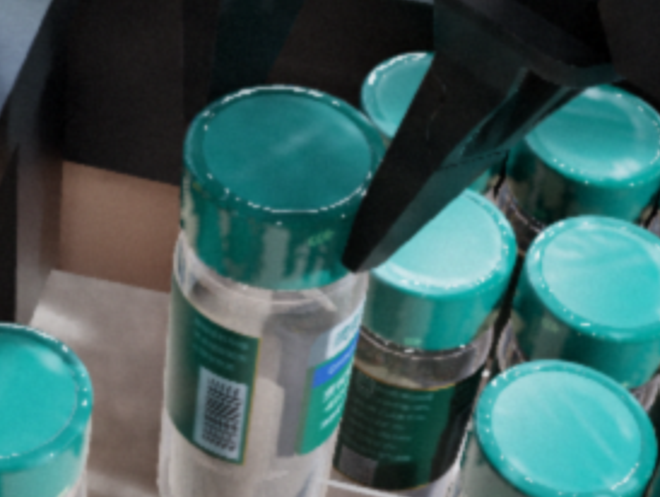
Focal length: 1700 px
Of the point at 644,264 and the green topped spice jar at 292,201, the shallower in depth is the green topped spice jar at 292,201.
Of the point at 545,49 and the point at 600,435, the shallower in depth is the point at 545,49.
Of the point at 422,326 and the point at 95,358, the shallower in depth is the point at 422,326.
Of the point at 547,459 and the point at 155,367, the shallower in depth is the point at 547,459.
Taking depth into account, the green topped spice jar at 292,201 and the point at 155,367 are 20.9cm apart.
